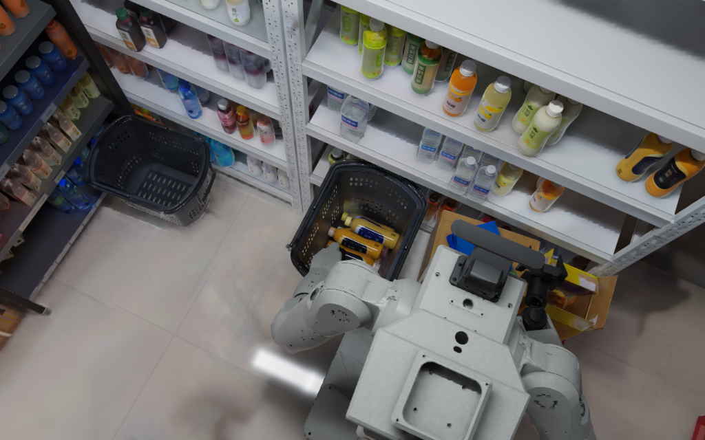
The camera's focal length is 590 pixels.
The small water bottle at (430, 140) — depth?
(1) 1.85 m
(2) 15.69 m
(3) 3.78 m
(4) 7.70 m

1

Say the depth of the yellow bottle at (357, 225).
(1) 2.32 m
(2) 1.19 m

1

What is the true 3D distance from the orange juice bottle at (456, 89) to the lemon juice bottle at (500, 100)?
(1) 0.08 m
(2) 0.03 m
(3) 0.05 m
(4) 0.11 m

4

Out of the large water bottle at (349, 120) and the point at (657, 429), which is closer in?
(1) the point at (657, 429)
(2) the large water bottle at (349, 120)

2

Can you see whether the point at (151, 335) or the lemon juice bottle at (500, 100) is farther from the camera?
(1) the point at (151, 335)
(2) the lemon juice bottle at (500, 100)

1

Which of these two is further from the camera: the empty black plastic basket at (188, 201), the orange juice bottle at (456, 89)?
(1) the orange juice bottle
(2) the empty black plastic basket

2

How far back from the lens is the point at (542, 119)?
(1) 4.28 m
(2) 0.85 m
(3) 2.50 m
(4) 1.46 m

4

Compute the norm of the vector from the small water bottle at (430, 140) to the large water bottle at (349, 120).
(1) 0.58 m
(2) 0.27 m

2

